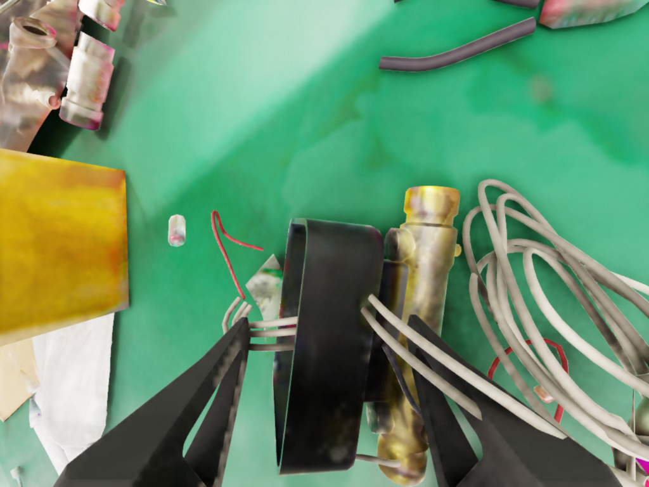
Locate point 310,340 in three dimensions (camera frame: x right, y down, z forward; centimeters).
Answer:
(-0.6, 4.3, 11.5)

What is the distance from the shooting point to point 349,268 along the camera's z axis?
0.115 metres

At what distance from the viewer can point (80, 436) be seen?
0.950 feet

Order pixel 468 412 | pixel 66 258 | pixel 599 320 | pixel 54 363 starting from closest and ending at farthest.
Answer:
pixel 468 412, pixel 599 320, pixel 66 258, pixel 54 363

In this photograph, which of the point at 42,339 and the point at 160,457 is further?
the point at 42,339

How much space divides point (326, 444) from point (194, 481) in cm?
6.0

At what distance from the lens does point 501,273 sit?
11.2 cm

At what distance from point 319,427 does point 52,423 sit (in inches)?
13.91

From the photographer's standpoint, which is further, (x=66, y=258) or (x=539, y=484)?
(x=66, y=258)

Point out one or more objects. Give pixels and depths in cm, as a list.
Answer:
- sensor assembly (321, 383): 11.8 cm
- pipe fitting (94, 63): 26.2 cm
- black handled pliers (432, 62): 16.7 cm

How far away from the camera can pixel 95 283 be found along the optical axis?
0.836 feet

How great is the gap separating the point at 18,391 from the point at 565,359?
0.622m

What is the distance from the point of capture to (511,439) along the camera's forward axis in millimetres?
64

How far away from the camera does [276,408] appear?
0.554ft

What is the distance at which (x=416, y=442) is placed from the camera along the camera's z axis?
5.80 inches

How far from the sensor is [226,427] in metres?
0.107

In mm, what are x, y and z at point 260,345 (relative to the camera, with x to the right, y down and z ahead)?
(-31, 49, 127)

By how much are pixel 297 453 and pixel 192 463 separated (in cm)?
4.4
